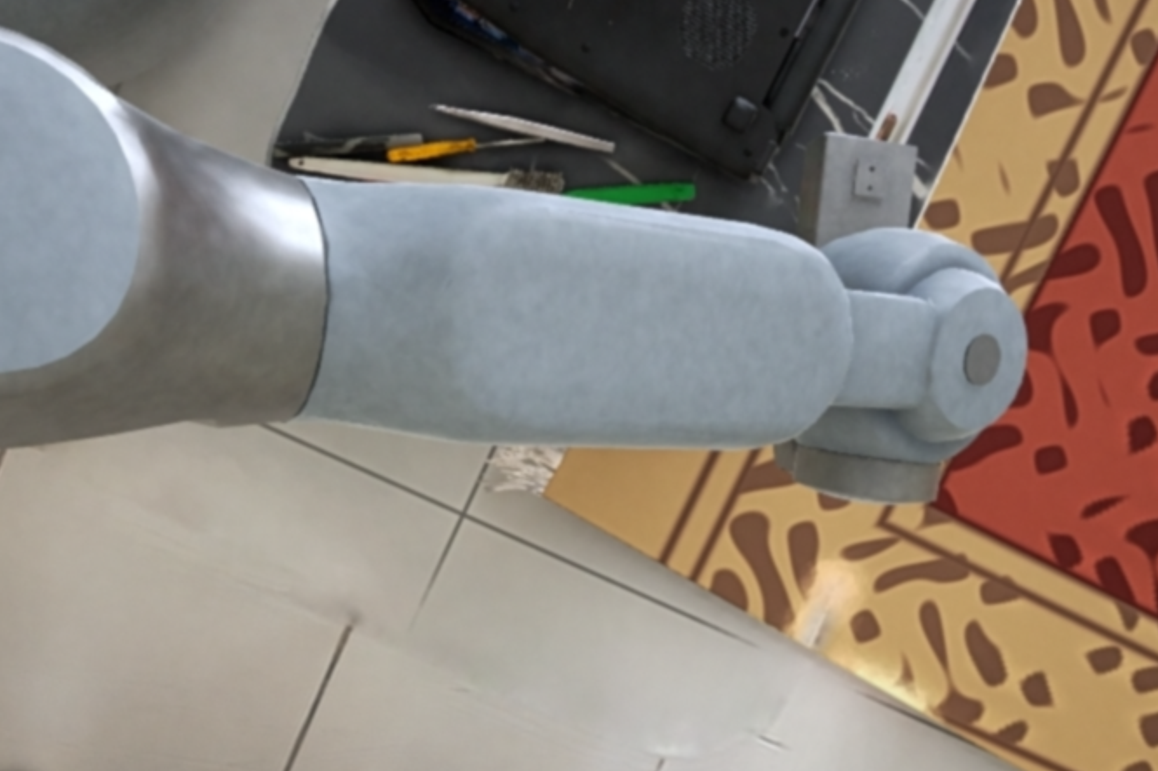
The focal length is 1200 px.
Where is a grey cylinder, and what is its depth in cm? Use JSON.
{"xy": [383, 141], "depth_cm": 73.9}
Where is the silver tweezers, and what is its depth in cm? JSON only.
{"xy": [570, 140], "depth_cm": 76.0}
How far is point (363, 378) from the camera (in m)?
0.329
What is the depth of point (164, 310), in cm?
27.2
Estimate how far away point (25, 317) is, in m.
0.249
